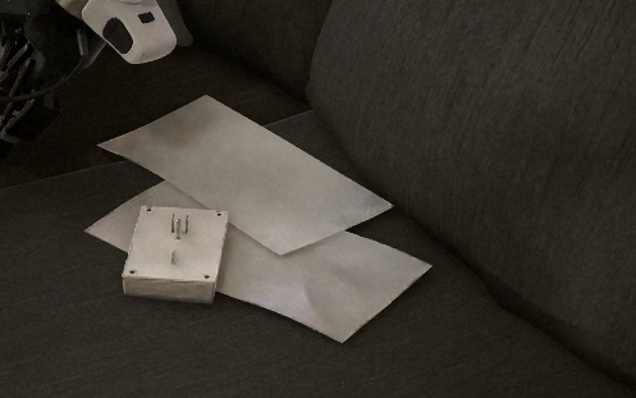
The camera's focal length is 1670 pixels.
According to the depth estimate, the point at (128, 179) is 160 cm from the camera.
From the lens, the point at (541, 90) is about 138 cm away.
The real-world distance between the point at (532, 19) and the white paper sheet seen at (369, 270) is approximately 27 cm.
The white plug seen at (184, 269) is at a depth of 144 cm.
